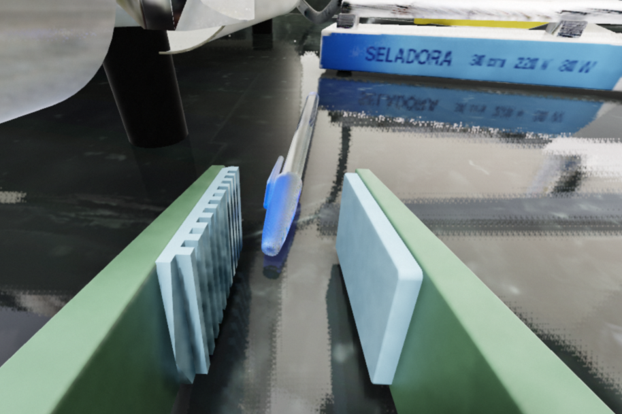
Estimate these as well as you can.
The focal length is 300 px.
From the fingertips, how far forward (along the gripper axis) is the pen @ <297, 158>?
~45 millimeters
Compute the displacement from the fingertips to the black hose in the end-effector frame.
right by 46 millimeters; up by 99 millimeters; forward by 389 millimeters
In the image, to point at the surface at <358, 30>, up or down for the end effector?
up
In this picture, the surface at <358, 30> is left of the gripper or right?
right
